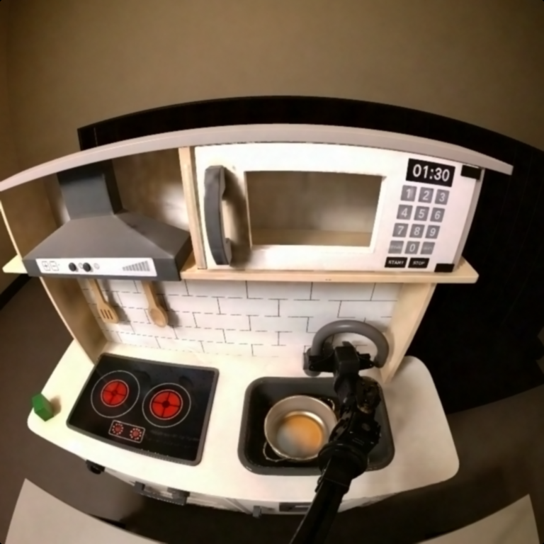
How far is the wooden slotted spatula at (108, 316) from me, looking through this camera? (Unit: inches) Digits only. 17.0
Farther one, the tap spout at (379, 336) or the spot at pixel (269, 93)? spot at pixel (269, 93)
Depth reading at the green block at (45, 409)? (Unit: inches) Digits only. 12.4
Is the spot at pixel (199, 485) at less than 5.3 inches from the camera? Answer yes or no. No.
Given the pot at (307, 423) and the spot at pixel (13, 406), return the one farther from the camera. spot at pixel (13, 406)
Determine whether the wooden spoon at (160, 317) or the spot at pixel (280, 53) is closer to the camera. wooden spoon at (160, 317)
